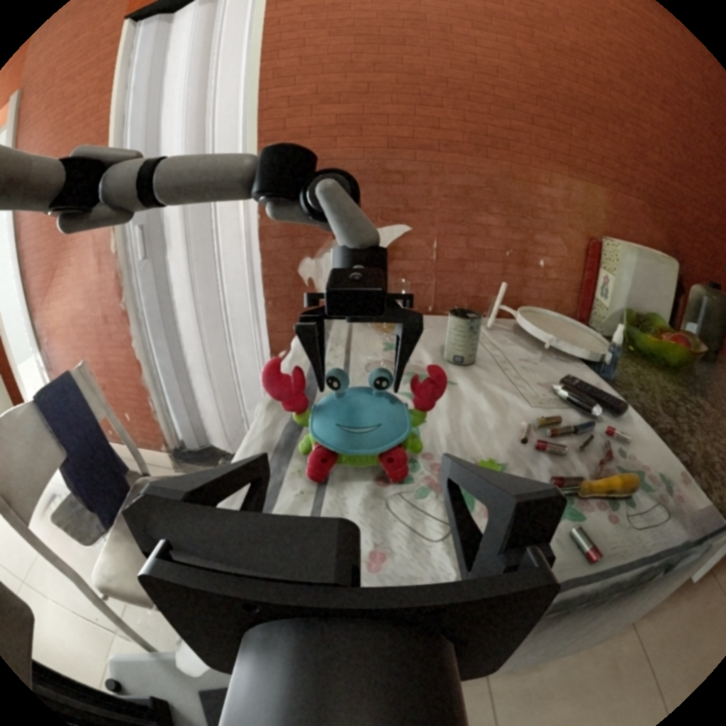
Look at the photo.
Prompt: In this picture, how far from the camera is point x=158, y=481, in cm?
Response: 8.7 cm

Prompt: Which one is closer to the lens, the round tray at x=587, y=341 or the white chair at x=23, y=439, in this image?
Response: the white chair

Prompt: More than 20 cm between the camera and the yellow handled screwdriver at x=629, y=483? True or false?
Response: true

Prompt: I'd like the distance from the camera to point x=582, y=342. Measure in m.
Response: 0.717 m

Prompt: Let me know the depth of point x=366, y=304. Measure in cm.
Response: 21.6 cm

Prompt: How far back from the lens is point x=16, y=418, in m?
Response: 0.380 m

